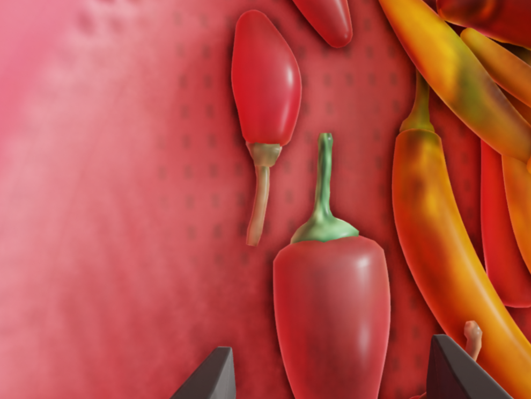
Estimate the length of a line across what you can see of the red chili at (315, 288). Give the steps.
True size ≈ 2.4 cm
Edge pixels: (273, 288), (389, 288)
Size in pixels = 389 − 273 = 116 px
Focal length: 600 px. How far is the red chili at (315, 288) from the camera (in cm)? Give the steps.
Depth = focal length × true size ÷ size in pixels = 600 × 2.4 ÷ 116 = 12.4 cm
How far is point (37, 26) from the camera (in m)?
0.113
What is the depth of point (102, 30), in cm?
12.4
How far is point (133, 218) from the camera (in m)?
0.129
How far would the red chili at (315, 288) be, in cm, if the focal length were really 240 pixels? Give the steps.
Depth = focal length × true size ÷ size in pixels = 240 × 2.4 ÷ 116 = 5.0 cm
